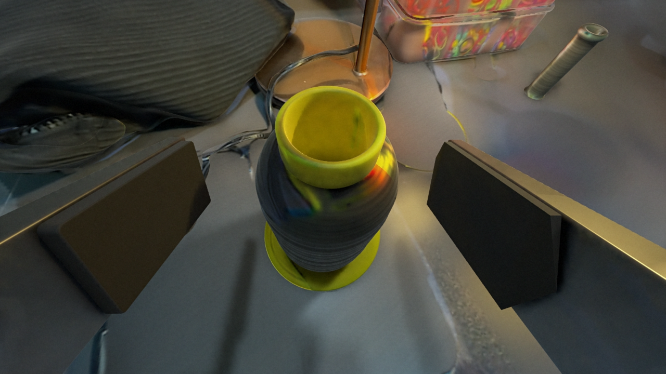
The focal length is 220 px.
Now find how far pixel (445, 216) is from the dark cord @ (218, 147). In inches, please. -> 5.9
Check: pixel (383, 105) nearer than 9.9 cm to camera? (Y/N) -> N
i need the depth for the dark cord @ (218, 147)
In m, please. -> 0.156
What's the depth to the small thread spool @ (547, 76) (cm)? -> 19.5
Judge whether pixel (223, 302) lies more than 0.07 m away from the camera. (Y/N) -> Y
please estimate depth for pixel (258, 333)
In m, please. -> 0.118
